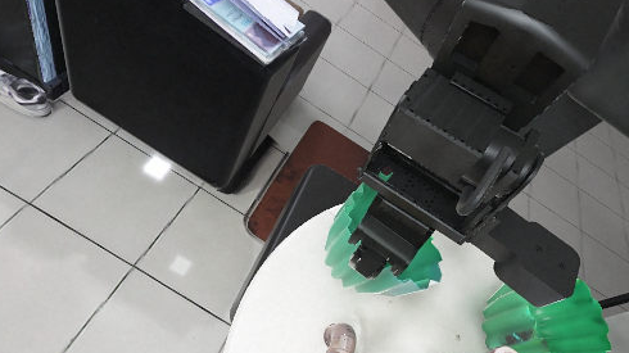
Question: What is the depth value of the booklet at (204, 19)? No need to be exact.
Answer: 1.04m

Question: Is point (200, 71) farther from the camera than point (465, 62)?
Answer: yep

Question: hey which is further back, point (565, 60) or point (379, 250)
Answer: point (379, 250)

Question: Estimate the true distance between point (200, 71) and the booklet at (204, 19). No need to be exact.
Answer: 0.15m

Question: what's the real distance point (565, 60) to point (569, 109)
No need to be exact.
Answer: 0.62m

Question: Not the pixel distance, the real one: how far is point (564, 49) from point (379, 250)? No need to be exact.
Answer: 0.19m

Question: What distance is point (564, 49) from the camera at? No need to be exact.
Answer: 0.22m

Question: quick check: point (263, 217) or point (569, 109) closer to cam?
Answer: point (569, 109)

